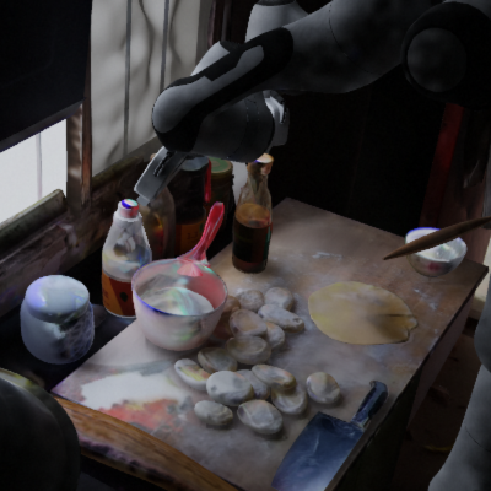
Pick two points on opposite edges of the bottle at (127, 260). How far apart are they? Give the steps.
Physical size: about 7.6 cm
Opposite edges: (102, 254), (143, 265)
Apparent size = sqrt((143 - 102)^2 + (265 - 254)^2) = 42 px
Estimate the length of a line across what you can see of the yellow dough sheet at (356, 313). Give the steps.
Physical size: about 18.7 cm
Opposite edges: (309, 313), (412, 313)
Apparent size = 412 - 309 = 103 px
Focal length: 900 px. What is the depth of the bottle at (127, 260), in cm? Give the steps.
Distance from the camera = focal length * physical size / apparent size = 900 * 7.6 / 42 = 162.9 cm
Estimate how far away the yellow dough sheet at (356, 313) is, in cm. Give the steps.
Distance from the camera = focal length * physical size / apparent size = 900 * 18.7 / 103 = 163.4 cm
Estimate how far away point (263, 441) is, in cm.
133.7
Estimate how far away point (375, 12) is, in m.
1.02
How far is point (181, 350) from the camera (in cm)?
150.1
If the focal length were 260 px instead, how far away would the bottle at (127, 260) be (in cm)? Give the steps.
Distance from the camera = focal length * physical size / apparent size = 260 * 7.6 / 42 = 47.0 cm
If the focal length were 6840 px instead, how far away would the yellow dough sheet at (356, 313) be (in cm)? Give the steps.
Distance from the camera = focal length * physical size / apparent size = 6840 * 18.7 / 103 = 1241.8 cm
